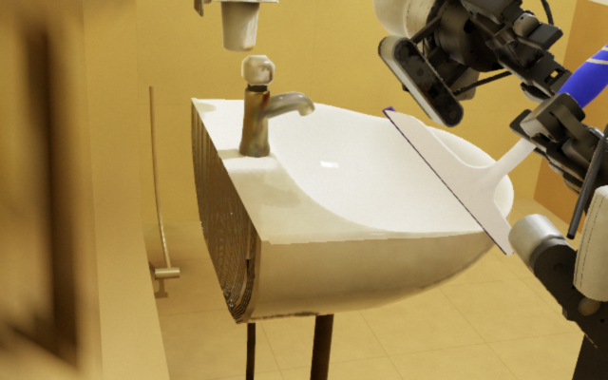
From the camera's viewpoint, the farther of point <351, 209> and the basin tap at <261, 100> is point <351, 209>.
From the camera's viewpoint, the farther of point <332, 227> and point <607, 336> is point <332, 227>.
From the camera's viewpoint, the farther of point <581, 239> and point <285, 305> is point <285, 305>.
From the camera's viewpoint, the farther of point <590, 198> and point <208, 109> is point <208, 109>.
In the real scene, point <607, 336> and the basin tap at <261, 100> are separated by 0.544 m, point to point.
Going straight from point <208, 109> to point <351, 209> covers 0.269 m.
The distance separating point <332, 227> and point <581, 239> is roughly 0.377 m.
